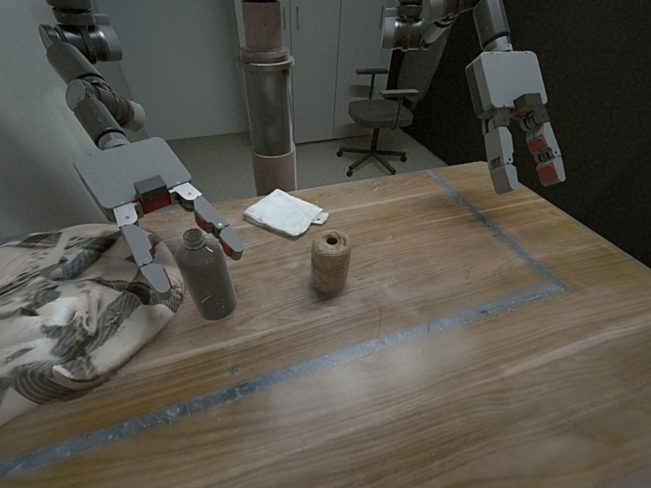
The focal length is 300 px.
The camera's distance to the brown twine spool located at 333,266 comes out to 19.3 inches.
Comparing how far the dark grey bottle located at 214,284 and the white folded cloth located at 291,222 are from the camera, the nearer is the dark grey bottle.
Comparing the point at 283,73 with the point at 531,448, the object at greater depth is the point at 283,73.
